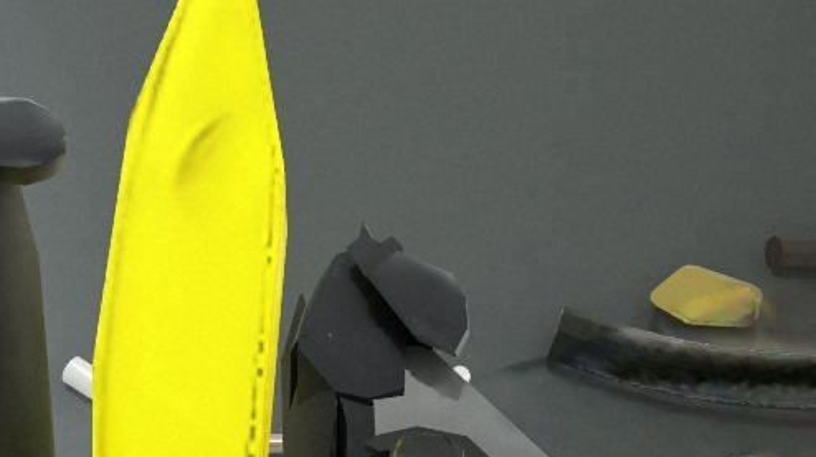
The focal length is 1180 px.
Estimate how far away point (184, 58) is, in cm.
13.4
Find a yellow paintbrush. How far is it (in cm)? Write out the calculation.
Location: (157, 400)
Edge pixels: (104, 288), (280, 303)
Size in pixels = √((280 - 104)² + (303 - 288)²) = 177 px
Physical size ≈ 1.8 cm
Distance from the camera = focal length × physical size / size in pixels = 1180 × 1.8 / 177 = 12.0 cm
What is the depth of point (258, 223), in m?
0.13
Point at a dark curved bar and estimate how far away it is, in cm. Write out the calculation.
Location: (706, 362)
Edge pixels: (678, 397), (689, 341)
Size in pixels = √((689 - 678)² + (397 - 341)²) = 57 px
Physical size ≈ 1.4 cm
Distance from the camera = focal length × physical size / size in pixels = 1180 × 1.4 / 57 = 29.0 cm
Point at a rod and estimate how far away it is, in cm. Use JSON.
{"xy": [790, 249], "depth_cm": 32.6}
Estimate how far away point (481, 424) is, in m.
0.10
